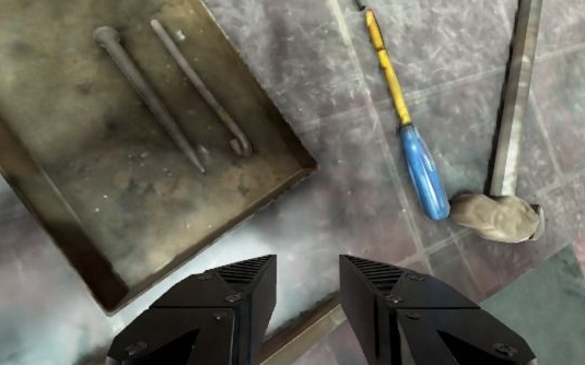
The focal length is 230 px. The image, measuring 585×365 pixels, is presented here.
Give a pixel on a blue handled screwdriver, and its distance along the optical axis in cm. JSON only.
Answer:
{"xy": [422, 160], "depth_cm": 20.6}

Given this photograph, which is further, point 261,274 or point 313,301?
point 313,301

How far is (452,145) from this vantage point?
0.783 feet

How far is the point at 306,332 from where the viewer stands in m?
0.17

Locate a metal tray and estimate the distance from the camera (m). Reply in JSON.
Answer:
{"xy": [81, 190], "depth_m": 0.168}

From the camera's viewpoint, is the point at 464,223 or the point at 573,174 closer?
the point at 464,223

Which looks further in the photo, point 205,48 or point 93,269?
point 205,48

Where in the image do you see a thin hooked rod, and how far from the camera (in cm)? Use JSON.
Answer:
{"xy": [186, 68], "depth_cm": 18.3}

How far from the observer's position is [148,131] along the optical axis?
0.18 meters

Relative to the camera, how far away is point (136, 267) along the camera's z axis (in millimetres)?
170

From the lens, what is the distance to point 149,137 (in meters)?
0.18

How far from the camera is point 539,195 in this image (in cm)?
25.7

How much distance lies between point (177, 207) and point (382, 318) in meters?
0.16

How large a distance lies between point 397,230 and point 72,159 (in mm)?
267

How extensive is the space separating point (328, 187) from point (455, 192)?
0.14 meters

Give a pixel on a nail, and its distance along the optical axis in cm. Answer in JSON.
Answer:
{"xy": [105, 35], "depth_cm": 16.8}

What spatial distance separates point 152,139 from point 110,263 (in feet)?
0.30

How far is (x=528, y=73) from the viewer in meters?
0.24

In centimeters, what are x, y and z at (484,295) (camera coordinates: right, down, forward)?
(20.3, 11.9, 23.0)

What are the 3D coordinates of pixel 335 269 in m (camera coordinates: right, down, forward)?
(0.039, 0.078, 0.202)

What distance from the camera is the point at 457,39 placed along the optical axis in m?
0.25
